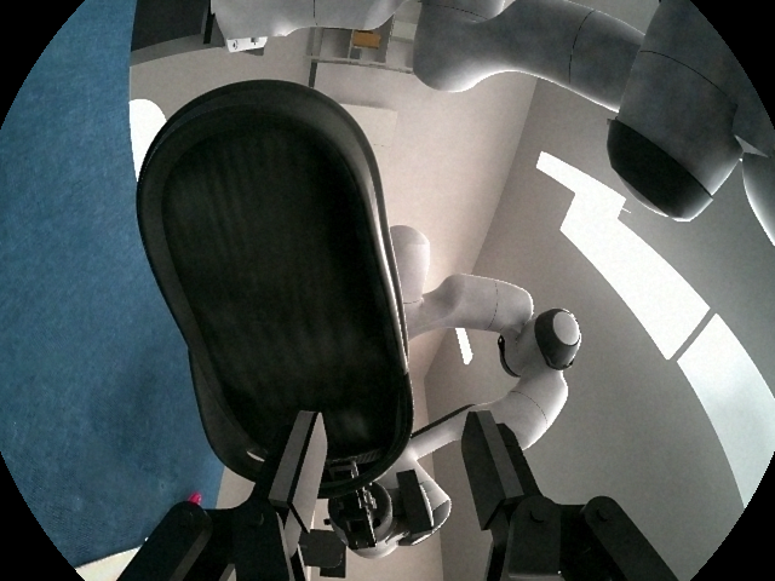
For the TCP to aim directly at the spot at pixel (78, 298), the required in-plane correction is 27.9 cm to the left and 1.9 cm up.
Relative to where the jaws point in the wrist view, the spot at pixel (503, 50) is 25.3 cm up.
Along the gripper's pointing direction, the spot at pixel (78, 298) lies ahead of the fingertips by 7.3 cm.
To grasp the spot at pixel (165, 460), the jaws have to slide left.
